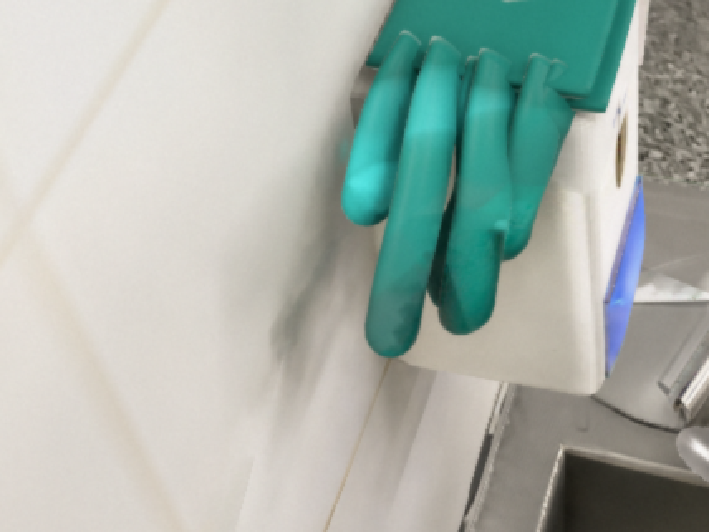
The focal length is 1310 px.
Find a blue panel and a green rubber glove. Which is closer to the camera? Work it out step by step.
Blue panel: pixel (623, 295), depth: about 58.2 cm
Green rubber glove: pixel (511, 14), depth: about 49.3 cm
Compare the depths: 49.3 < 58.2
Closer to the camera: green rubber glove
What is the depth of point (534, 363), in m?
0.593
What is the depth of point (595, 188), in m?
0.503
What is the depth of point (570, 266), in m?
0.534
